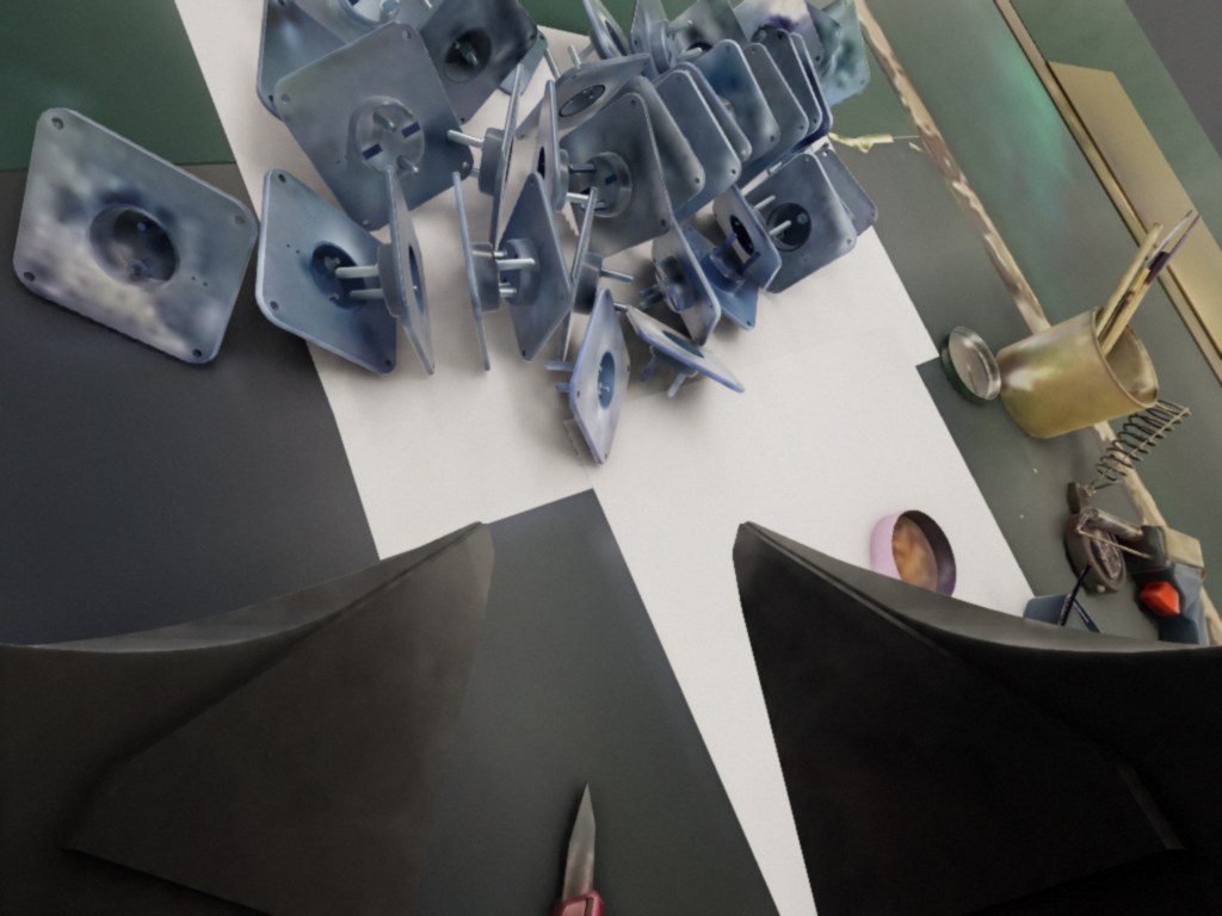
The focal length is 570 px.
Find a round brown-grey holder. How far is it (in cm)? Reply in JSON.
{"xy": [1118, 583], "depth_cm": 46.6}
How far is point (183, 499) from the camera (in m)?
0.205
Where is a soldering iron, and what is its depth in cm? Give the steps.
Pixel: (1164, 554)
Edges: (1136, 584), (1194, 537)
Size in the image = √((1194 − 1136)² + (584 − 537)²) = 75 px
Actual size ≈ 6.4 cm
Depth = focal length × actual size / size in the image = 570 × 6.4 / 75 = 48.6 cm
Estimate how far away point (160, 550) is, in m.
0.198
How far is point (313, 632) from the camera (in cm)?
5.7
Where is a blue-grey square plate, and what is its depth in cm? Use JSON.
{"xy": [604, 342], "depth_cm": 26.5}
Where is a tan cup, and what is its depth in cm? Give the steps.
Pixel: (1069, 392)
Edges: (1053, 327), (1095, 424)
Size in the image = √((1095 − 1053)² + (424 − 327)²) = 106 px
Actual size ≈ 8.6 cm
Depth = focal length × actual size / size in the image = 570 × 8.6 / 106 = 46.2 cm
